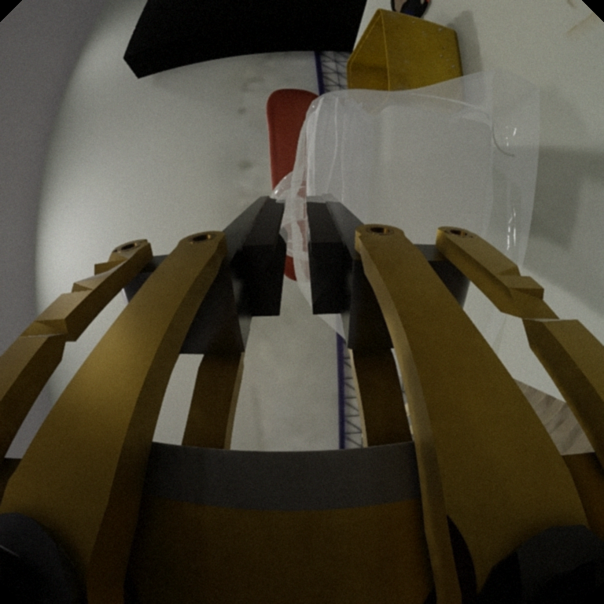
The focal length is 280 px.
Relative to the camera, point (425,68) sits at a depth of 21 centimetres.
The depth of point (301,98) is 74 centimetres.
Of point (429,447) and point (242,230), the one with the larger depth is point (242,230).
Of point (322,233) and point (178,528), the one farther from the camera is point (322,233).
